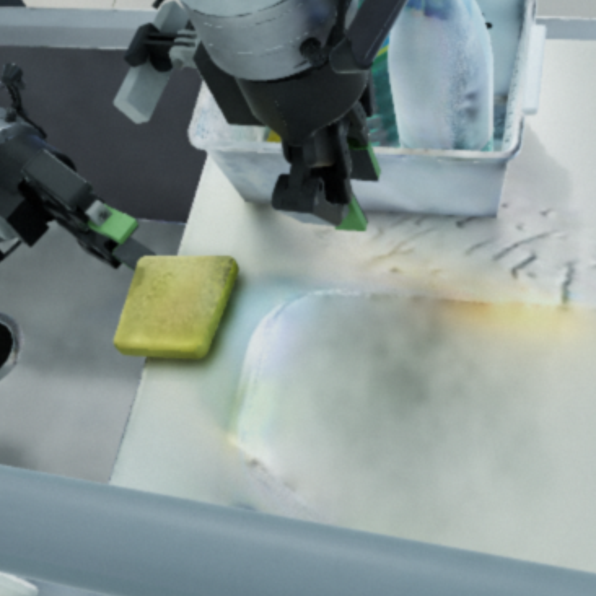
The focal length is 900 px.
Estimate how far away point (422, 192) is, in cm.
74.8
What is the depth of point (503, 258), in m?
0.750
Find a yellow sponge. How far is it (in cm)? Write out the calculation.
Position in the image: (194, 297)
Opposite edges: (160, 356), (191, 255)
Apparent size = √((191 − 160)² + (356 − 255)²) = 106 px
Actual size ≈ 9.3 cm
Depth = focal length × actual size / apparent size = 900 × 9.3 / 106 = 79.0 cm
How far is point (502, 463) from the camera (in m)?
0.675
